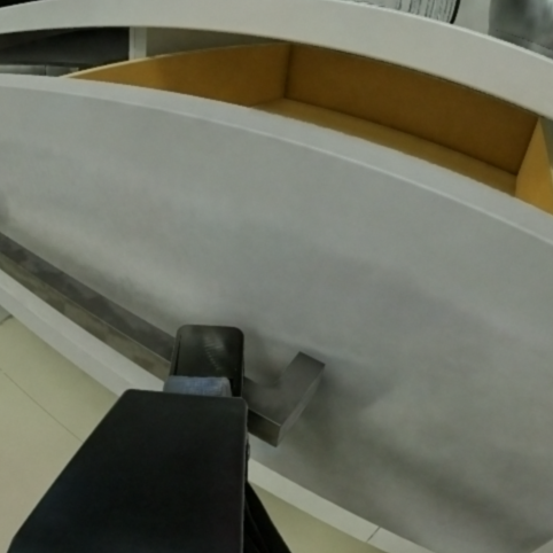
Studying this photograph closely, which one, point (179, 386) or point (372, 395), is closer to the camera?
point (179, 386)

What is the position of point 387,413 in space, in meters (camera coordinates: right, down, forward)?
(0.037, 0.045, 0.133)

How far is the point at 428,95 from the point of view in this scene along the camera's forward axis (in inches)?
20.70

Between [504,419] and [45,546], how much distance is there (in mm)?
120

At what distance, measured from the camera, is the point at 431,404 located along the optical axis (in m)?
0.121

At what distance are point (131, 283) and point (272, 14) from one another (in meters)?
0.234

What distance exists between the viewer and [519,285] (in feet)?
0.296

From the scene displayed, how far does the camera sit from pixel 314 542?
729 mm

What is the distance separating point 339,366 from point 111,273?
107mm

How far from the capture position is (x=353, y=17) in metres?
0.255

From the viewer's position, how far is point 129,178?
0.469ft

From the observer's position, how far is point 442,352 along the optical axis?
0.364 feet

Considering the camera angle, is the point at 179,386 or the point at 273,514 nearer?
the point at 179,386

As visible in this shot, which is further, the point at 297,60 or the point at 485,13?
the point at 485,13

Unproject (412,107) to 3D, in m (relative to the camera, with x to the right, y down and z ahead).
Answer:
(0.185, -0.239, 0.546)

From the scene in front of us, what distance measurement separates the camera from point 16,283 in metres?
0.253

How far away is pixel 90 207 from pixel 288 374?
105 millimetres
